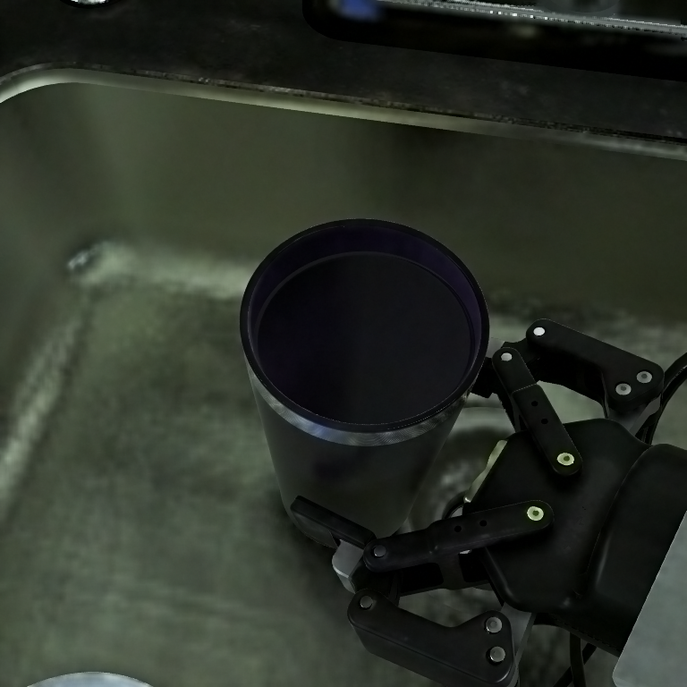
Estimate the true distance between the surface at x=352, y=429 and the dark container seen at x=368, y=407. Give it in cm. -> 1.9 cm
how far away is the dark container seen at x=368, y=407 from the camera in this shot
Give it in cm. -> It's roughly 28.1 cm from the lens.
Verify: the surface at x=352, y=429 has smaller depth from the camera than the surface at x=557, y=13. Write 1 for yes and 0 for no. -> 1
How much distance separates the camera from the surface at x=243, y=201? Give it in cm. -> The surface at x=243, y=201 sits about 44.0 cm away.
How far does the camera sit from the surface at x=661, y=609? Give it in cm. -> Estimated at 17.9 cm.
